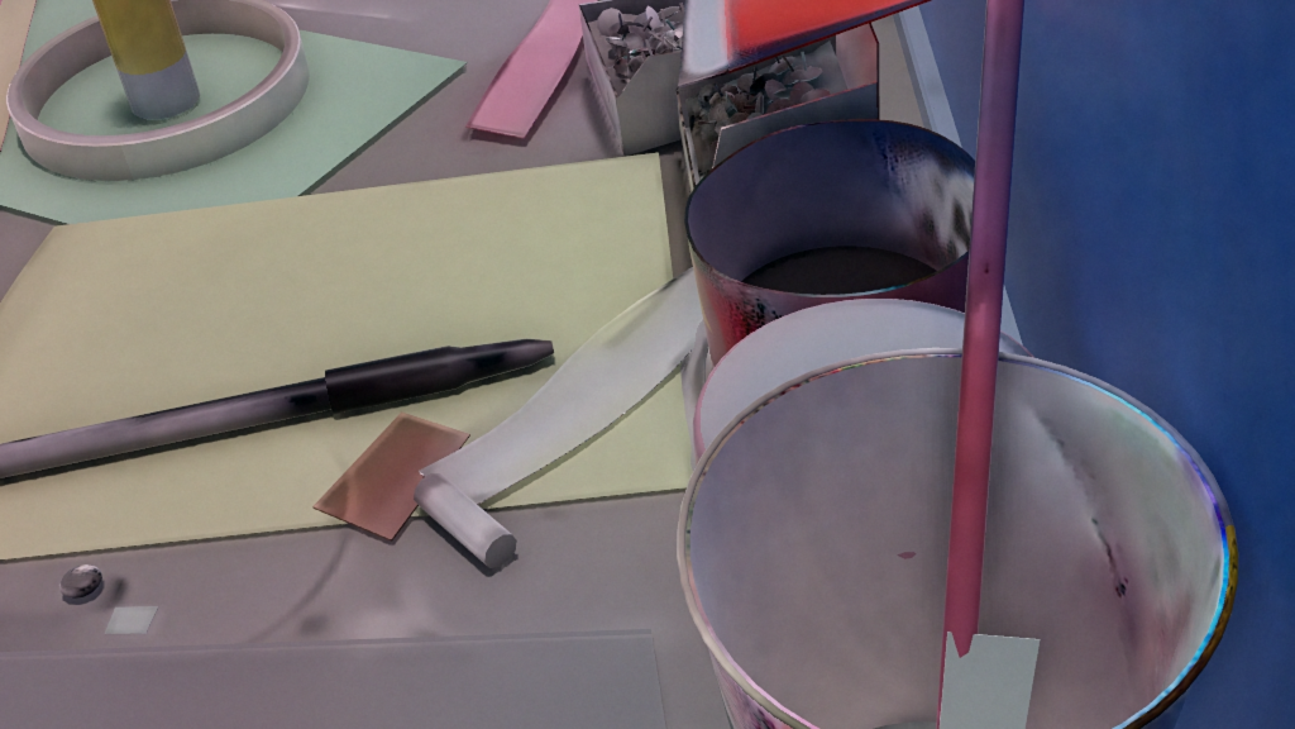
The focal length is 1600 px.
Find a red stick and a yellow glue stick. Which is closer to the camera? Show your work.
Red stick: pixel (989, 275), depth ≈ 22.9 cm
Yellow glue stick: pixel (143, 70), depth ≈ 46.1 cm
Compare the depths: 22.9 < 46.1
Closer to the camera: red stick
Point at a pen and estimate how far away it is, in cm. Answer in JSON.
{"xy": [162, 428], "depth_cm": 35.9}
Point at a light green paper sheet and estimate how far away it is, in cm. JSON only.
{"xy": [338, 119], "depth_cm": 46.3}
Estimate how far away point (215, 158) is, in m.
0.452
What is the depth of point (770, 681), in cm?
26.1
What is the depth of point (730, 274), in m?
0.368
